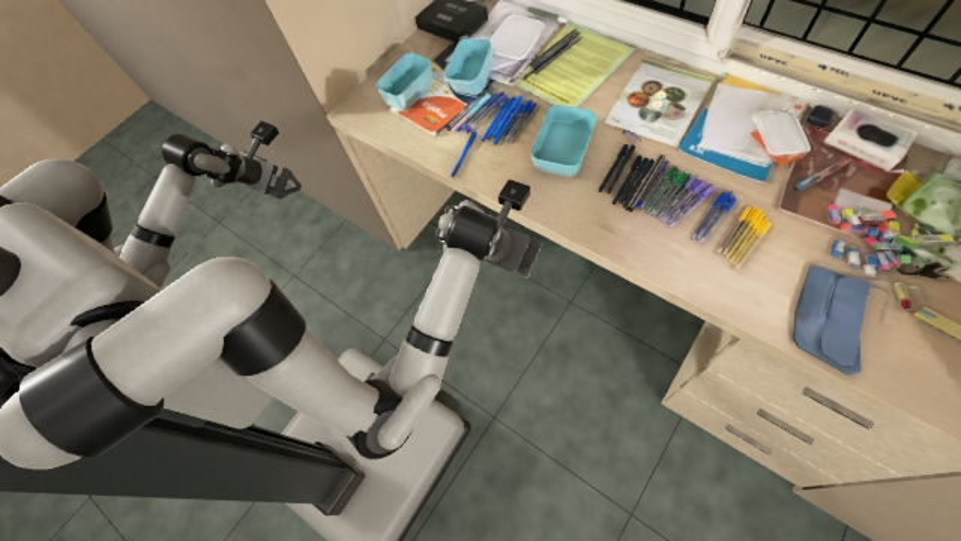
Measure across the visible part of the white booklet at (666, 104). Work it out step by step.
Actual span ≈ 18.8 cm
Endpoints: (627, 83), (692, 118)
Span in the image = √((692 - 627)² + (118 - 83)²) = 74 px
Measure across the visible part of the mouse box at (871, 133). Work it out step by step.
Actual span ≈ 9.1 cm
Endpoints: (861, 158), (878, 118)
Span in the image = √((878 - 861)² + (158 - 118)²) = 43 px
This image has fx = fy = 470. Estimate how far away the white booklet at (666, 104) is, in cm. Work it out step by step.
Depth = focal length · actual span / span in the image = 470 · 18.8 / 74 = 119.4 cm
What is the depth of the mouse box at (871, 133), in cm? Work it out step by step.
Depth = focal length · actual span / span in the image = 470 · 9.1 / 43 = 99.5 cm
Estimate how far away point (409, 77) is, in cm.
128.4
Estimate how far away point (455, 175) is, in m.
1.13
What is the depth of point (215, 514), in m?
1.54
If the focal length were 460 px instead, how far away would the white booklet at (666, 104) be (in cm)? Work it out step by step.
Depth = focal length · actual span / span in the image = 460 · 18.8 / 74 = 116.9 cm
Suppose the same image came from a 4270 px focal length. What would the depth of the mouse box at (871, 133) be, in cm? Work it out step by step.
Depth = focal length · actual span / span in the image = 4270 · 9.1 / 43 = 903.7 cm
